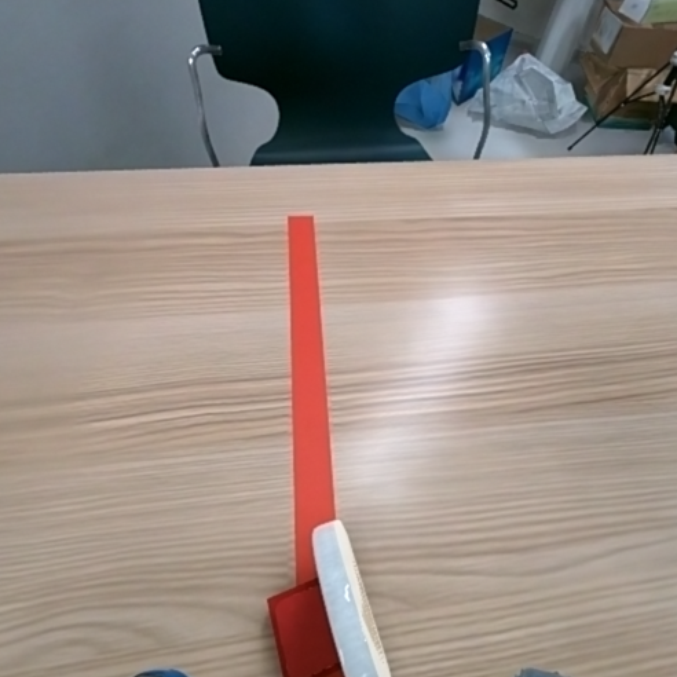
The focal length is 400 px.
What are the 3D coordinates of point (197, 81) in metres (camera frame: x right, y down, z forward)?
(-0.217, -0.404, 0.657)

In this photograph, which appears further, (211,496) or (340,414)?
(340,414)

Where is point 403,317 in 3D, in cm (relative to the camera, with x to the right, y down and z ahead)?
(4.5, -1.3, 25.8)

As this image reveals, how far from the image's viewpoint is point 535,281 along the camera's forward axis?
0.274 metres

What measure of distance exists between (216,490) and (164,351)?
0.301ft

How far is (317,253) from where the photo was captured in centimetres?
28.9

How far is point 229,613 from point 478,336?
7.79 inches

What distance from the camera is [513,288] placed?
0.270 meters

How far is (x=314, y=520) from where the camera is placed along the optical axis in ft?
0.631

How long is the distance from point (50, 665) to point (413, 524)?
160 mm

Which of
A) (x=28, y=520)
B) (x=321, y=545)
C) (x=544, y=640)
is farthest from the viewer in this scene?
(x=28, y=520)

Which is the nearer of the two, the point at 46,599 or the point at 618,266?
the point at 46,599

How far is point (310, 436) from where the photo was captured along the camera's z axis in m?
0.215

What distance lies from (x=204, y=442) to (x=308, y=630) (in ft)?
0.342

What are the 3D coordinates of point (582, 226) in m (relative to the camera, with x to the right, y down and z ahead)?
(0.198, -0.088, 0.305)

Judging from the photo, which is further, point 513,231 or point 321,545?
point 513,231

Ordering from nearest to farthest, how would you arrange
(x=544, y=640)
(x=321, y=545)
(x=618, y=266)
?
1. (x=321, y=545)
2. (x=544, y=640)
3. (x=618, y=266)

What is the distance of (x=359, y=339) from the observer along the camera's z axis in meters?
0.249

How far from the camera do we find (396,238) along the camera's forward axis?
297 millimetres

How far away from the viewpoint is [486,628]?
0.546ft

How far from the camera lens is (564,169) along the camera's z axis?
13.56 inches

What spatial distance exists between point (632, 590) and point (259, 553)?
17.4cm

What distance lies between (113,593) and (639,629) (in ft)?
0.764
